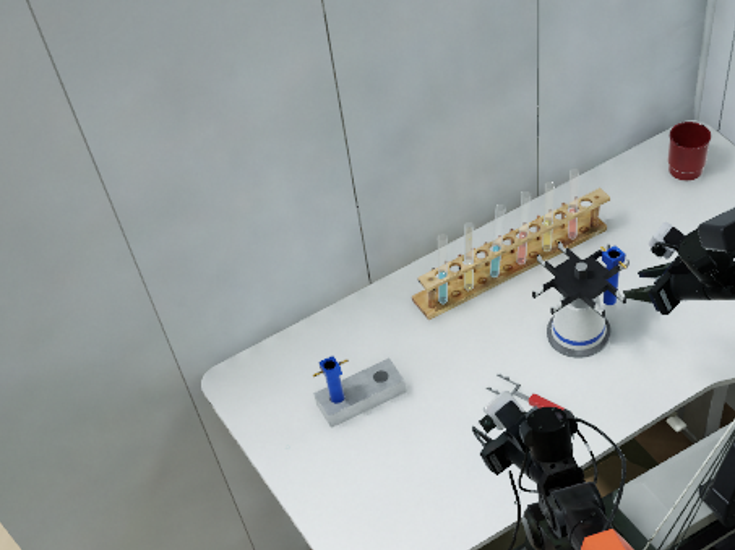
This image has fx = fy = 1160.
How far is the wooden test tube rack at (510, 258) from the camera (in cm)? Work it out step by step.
Actual size ≈ 40.3 cm
Edges: (413, 302), (600, 209)
Size in pixels = √((600 − 413)² + (302 − 209)²) = 209 px
Distance from the camera = focal length × actual size / size in pixels = 1160 × 40.3 / 209 = 223.7 cm
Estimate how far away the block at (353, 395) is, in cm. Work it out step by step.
Actual size ≈ 15.5 cm
Edges: (321, 411), (400, 373)
Size in pixels = √((400 − 321)² + (411 − 373)²) = 88 px
Distance from the camera = focal length × actual size / size in pixels = 1160 × 15.5 / 88 = 204.3 cm
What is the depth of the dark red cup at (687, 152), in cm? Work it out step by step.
Actual size ≈ 11.6 cm
Edges: (686, 181), (690, 121)
Size in pixels = √((690 − 686)² + (181 − 121)²) = 60 px
Distance from the camera = focal length × actual size / size in pixels = 1160 × 11.6 / 60 = 224.3 cm
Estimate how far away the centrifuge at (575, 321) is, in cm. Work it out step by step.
Actual size ≈ 18.0 cm
Edges: (571, 356), (584, 258)
Size in pixels = √((584 − 571)² + (356 − 258)²) = 99 px
Distance from the camera = focal length × actual size / size in pixels = 1160 × 18.0 / 99 = 210.9 cm
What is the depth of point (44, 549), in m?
2.169
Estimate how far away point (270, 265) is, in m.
2.030
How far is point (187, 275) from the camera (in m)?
1.934
